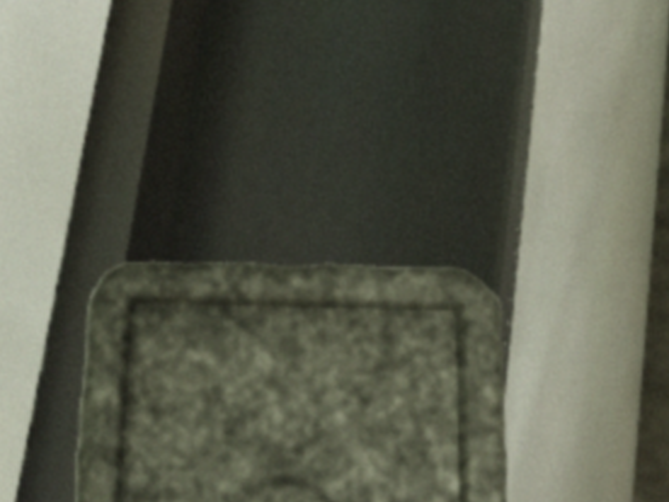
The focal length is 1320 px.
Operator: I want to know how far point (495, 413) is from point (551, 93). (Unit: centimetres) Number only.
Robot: 53.6
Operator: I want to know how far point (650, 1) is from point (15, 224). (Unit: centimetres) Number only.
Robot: 88.1
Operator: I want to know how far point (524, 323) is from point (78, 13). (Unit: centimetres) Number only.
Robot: 43.4
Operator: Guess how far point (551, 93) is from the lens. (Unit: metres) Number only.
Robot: 0.673
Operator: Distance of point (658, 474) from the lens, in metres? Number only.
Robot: 1.080
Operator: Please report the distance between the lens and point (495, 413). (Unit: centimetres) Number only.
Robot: 15.3
